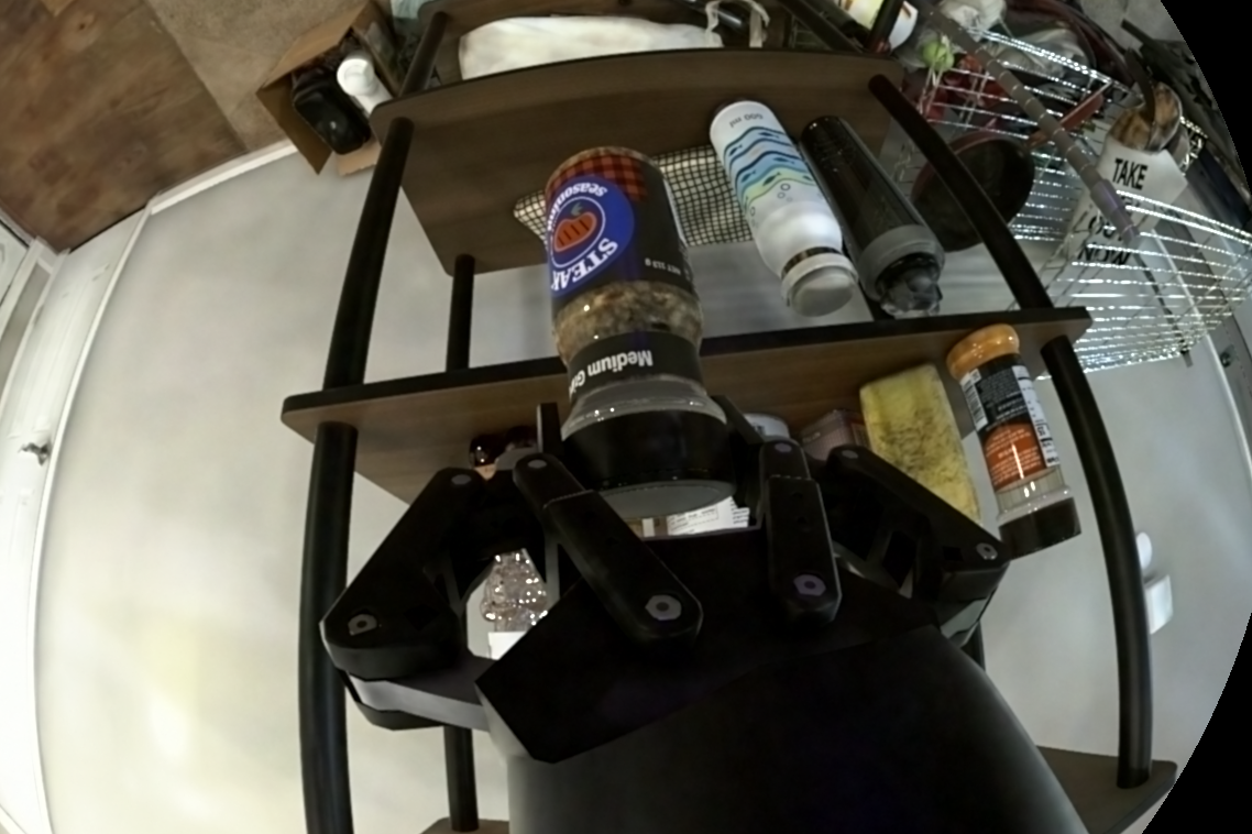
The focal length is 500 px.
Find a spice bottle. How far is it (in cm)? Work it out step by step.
Position in the image: (593, 214)
Edge pixels: (550, 296), (696, 282)
Span in the image = sqrt((696 - 550)^2 + (296 - 282)^2) = 147 px
Actual span: about 4.9 cm
Depth = focal length * actual span / span in the image = 500 * 4.9 / 147 = 16.7 cm
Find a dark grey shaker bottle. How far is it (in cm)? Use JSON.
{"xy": [864, 200], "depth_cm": 38.9}
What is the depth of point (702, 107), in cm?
45.8
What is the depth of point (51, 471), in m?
0.821
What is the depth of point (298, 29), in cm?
86.2
